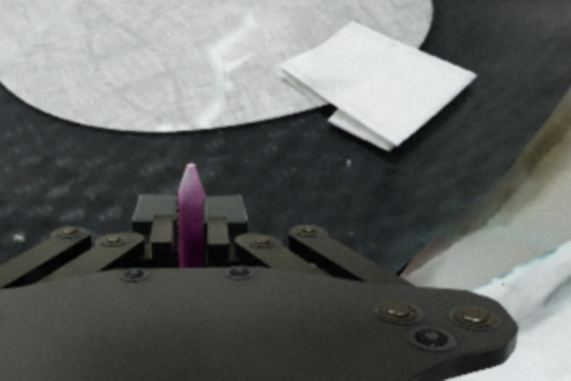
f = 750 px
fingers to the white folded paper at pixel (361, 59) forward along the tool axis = 33.2 cm.
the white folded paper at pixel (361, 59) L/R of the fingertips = Right.
